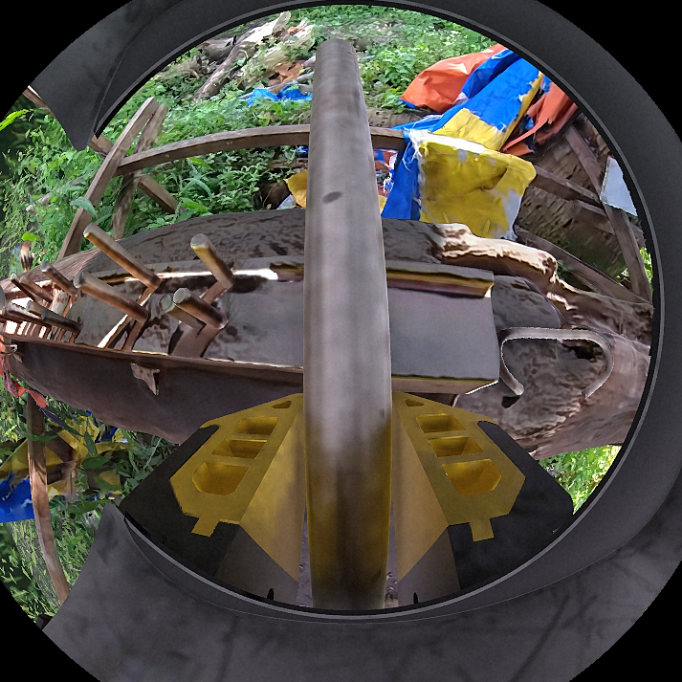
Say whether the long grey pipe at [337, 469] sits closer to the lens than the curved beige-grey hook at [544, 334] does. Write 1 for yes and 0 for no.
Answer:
1
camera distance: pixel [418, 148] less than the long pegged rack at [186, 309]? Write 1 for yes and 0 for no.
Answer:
0
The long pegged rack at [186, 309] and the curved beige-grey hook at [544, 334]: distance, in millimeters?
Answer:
about 228 mm
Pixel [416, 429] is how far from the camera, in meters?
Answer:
about 0.065 m
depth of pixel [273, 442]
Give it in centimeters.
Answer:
about 6.1 cm
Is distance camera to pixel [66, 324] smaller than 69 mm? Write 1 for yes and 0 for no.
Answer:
0
